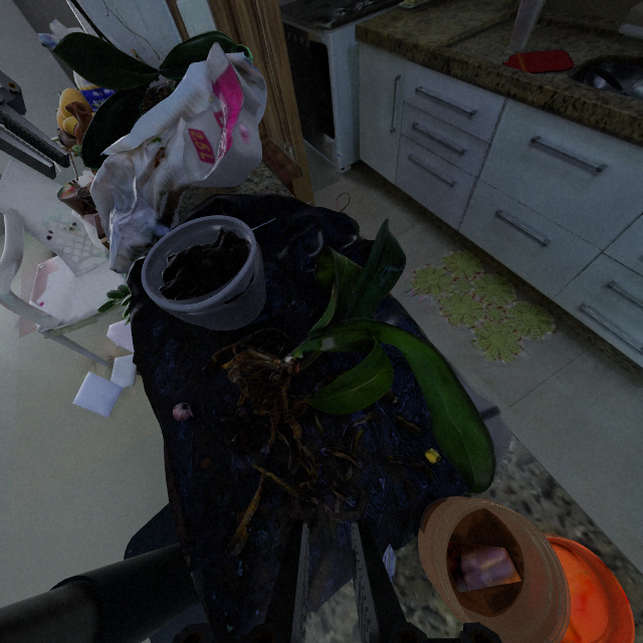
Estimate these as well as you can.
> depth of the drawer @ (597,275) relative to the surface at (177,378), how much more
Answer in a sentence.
The depth gap between the surface at (177,378) and the farther drawer @ (597,275) is 751 mm.
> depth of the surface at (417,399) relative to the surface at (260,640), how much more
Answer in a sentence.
The depth gap between the surface at (260,640) and the farther surface at (417,399) is 253 mm.
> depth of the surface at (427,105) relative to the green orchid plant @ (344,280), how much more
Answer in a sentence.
The depth gap between the green orchid plant @ (344,280) and the farther surface at (427,105) is 1039 mm.
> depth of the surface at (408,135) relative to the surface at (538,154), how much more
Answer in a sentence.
The depth gap between the surface at (538,154) and the farther surface at (408,135) is 526 mm.
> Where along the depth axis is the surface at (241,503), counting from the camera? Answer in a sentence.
The distance between the lens and the surface at (241,503) is 300 mm.
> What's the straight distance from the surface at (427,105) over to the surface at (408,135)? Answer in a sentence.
The straight-line distance between the surface at (427,105) and the surface at (408,135) is 215 mm.
